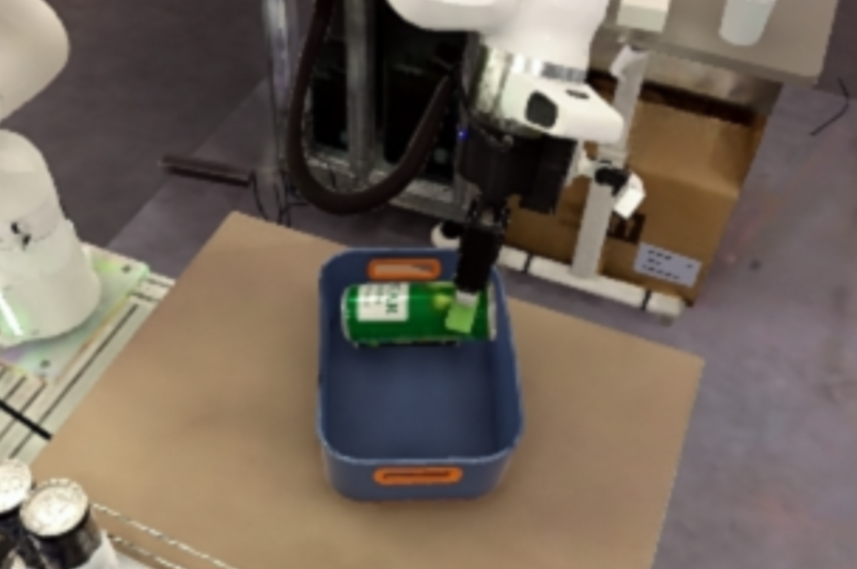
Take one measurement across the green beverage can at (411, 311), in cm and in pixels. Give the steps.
Real size: about 13.3 cm
Opposite edges: (341, 314), (495, 309)
Size in pixels = sqrt((495 - 341)^2 + (314 - 309)^2) = 154 px
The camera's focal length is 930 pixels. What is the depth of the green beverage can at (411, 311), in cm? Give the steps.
Distance = focal length * real size / size in pixels = 930 * 13.3 / 154 = 80.3 cm
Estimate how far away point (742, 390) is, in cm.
216.9
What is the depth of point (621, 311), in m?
2.319
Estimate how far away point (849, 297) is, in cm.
237.5
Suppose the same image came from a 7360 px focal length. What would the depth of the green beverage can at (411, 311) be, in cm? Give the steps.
Distance = focal length * real size / size in pixels = 7360 * 13.3 / 154 = 635.6 cm
